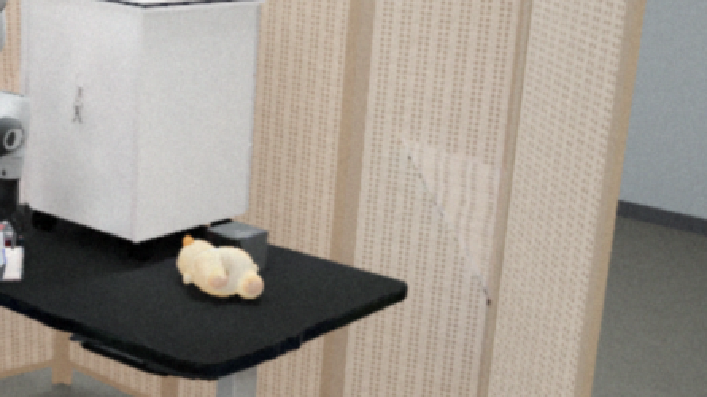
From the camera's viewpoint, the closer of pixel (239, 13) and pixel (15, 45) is pixel (239, 13).
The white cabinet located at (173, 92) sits 2.81 m from the camera.
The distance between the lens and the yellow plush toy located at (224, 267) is 2.65 m.
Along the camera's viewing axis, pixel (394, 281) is 2.89 m out.
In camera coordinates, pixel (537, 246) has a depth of 2.35 m.
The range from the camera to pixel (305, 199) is 3.31 m.
